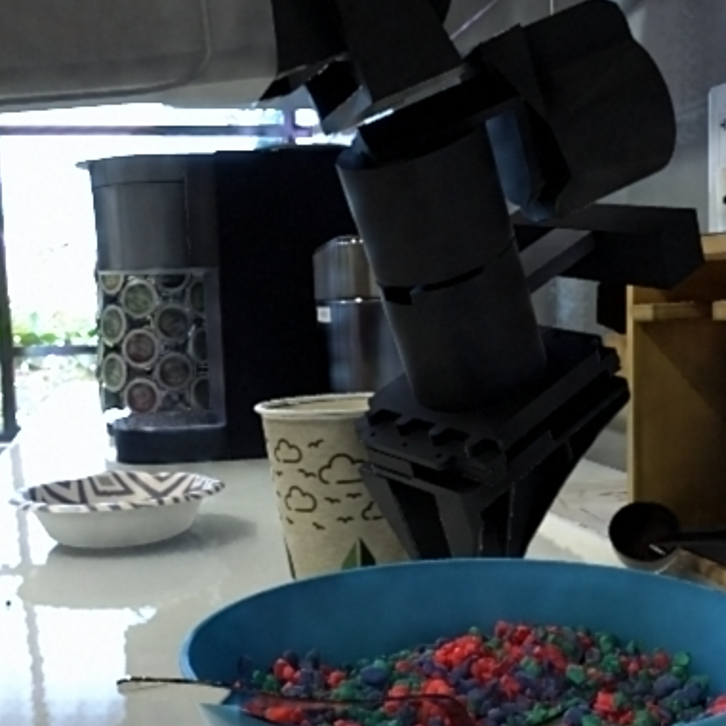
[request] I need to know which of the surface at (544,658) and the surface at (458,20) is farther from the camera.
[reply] the surface at (458,20)
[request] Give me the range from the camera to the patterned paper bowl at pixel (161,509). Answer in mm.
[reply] approx. 737 mm
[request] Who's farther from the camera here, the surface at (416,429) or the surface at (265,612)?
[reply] the surface at (416,429)
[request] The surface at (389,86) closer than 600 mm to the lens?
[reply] yep
